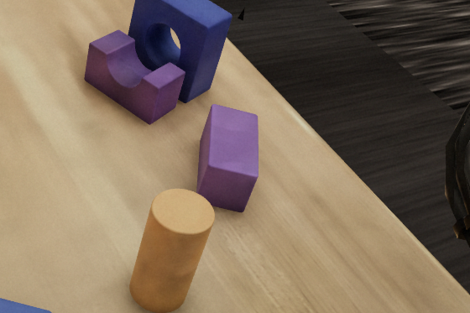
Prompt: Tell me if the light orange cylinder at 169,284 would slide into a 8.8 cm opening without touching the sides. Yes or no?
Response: yes

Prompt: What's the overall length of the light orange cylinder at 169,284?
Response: 8.4 cm

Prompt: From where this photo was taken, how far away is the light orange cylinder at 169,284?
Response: 42.8 cm

